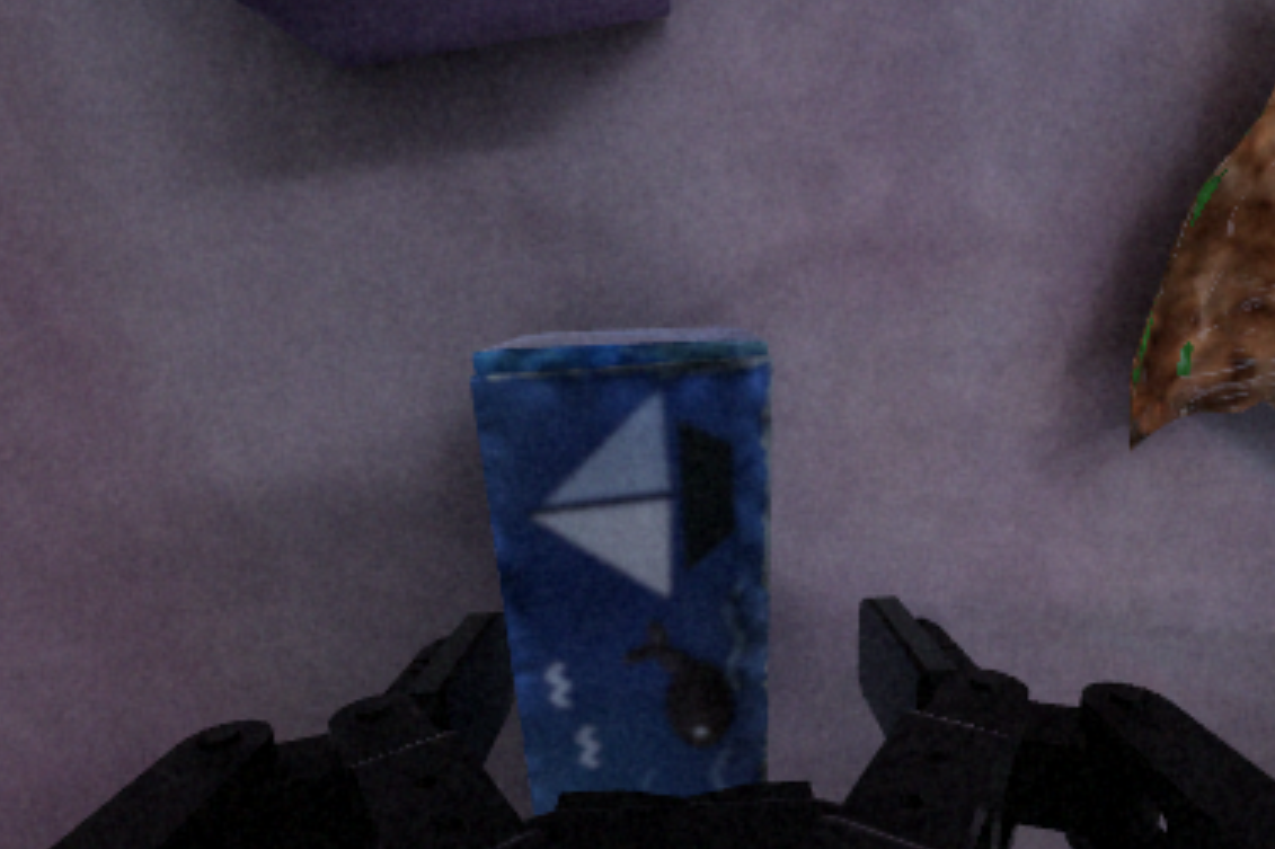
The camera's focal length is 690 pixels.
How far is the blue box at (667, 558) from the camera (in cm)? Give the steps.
True span ≈ 4.7 cm
Opposite edges: (500, 578), (770, 546)
Apparent span = sqrt((770 - 500)^2 + (578 - 546)^2) = 272 px
Depth = focal length * true span / apparent span = 690 * 4.7 / 272 = 11.9 cm
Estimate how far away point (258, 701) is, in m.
0.19
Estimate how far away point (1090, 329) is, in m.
0.17
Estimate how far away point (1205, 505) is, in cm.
18.4
